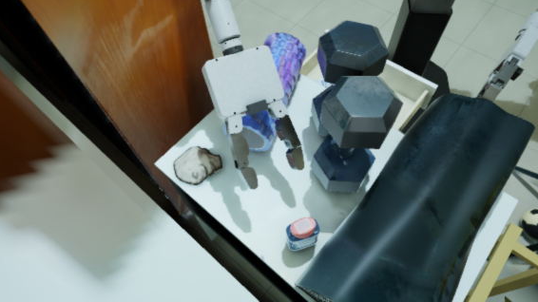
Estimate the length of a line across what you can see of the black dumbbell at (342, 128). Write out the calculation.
Physical span ≈ 13.0 cm
Endpoints: (320, 117), (380, 147)
Span in pixels = sqrt((380 - 320)^2 + (147 - 117)^2) = 67 px
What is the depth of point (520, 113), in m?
1.90
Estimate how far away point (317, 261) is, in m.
0.77
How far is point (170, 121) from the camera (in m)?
1.26
